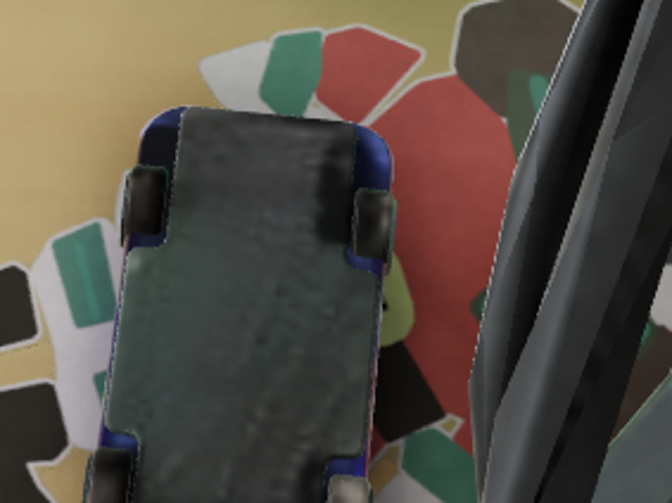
The toy car seen at 262,335 is at a depth of thirty-four centimetres.
The camera sees pixel 283,202 at a depth of thirty-five centimetres.
The range from the camera to pixel 77,122 is thirty-eight centimetres.
